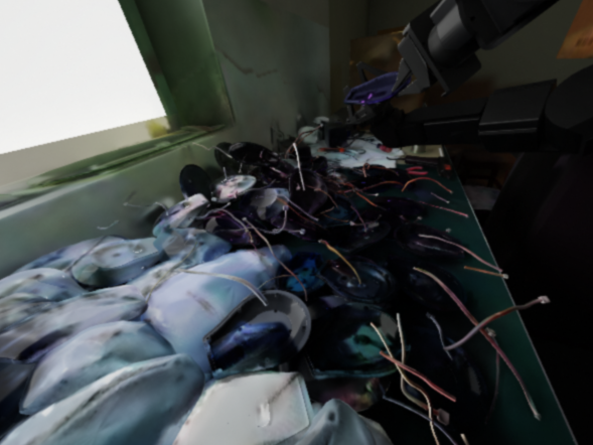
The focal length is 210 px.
Operator: Is the white sheet at (x=377, y=152) nearer than 140 centimeters to the camera or not? True or false?
Robot: True.
Operator: Is the dark rounded shell at (x=365, y=332) nearer than 40 centimeters to the camera or not? True or false?
Robot: True.
Operator: Is the spot at (x=283, y=397) nearer than 9 centimeters to the camera or not? True or false?
Robot: False.
Operator: Is the spot at (x=161, y=272) nearer than 40 centimeters to the camera or not? True or false?
Robot: True.
Operator: Is the spot at (x=259, y=304) nearer than 60 centimeters to the camera or not? True or false?
Robot: True.
Operator: Is the spot at (x=84, y=337) nearer than 40 centimeters to the camera or not? True or false?
Robot: True.
Operator: Of the spot at (x=425, y=319) and the spot at (x=67, y=357), is the latter farther from the camera? True or false?
Robot: False.
